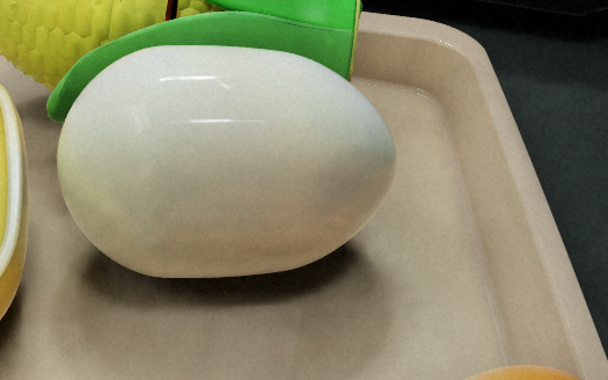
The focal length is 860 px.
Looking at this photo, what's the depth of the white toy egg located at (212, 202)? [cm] 12.7 centimeters
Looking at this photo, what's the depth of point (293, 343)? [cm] 14.1 centimeters
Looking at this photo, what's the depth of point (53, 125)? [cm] 18.4 centimeters
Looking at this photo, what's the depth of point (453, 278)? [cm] 15.7 centimeters
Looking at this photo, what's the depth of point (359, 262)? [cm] 15.8 centimeters
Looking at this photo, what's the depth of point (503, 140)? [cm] 17.4 centimeters
